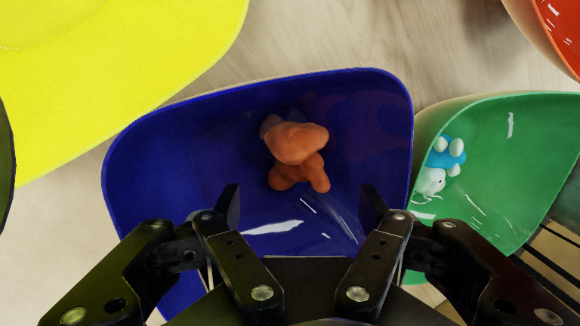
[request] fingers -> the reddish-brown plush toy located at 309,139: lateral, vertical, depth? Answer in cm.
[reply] 0.9cm to the right, 1.8cm up and 5.8cm forward, relative to the hand.
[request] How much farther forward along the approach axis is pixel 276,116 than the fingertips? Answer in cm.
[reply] Looks like 8.2cm.
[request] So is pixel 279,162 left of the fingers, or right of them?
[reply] Left, no doubt.
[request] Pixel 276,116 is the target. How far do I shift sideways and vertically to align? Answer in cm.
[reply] Slide 1.7cm to the left and 3.0cm up.
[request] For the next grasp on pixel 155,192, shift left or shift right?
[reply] left
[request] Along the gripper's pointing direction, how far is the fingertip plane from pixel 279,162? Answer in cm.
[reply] About 8.2cm along the axis.
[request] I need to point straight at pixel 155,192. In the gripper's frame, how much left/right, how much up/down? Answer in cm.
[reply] The alignment correction needed for pixel 155,192 in the gripper's frame is 10.0cm to the left and 1.4cm down.
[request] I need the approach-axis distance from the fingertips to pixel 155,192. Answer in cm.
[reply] About 3.4cm.
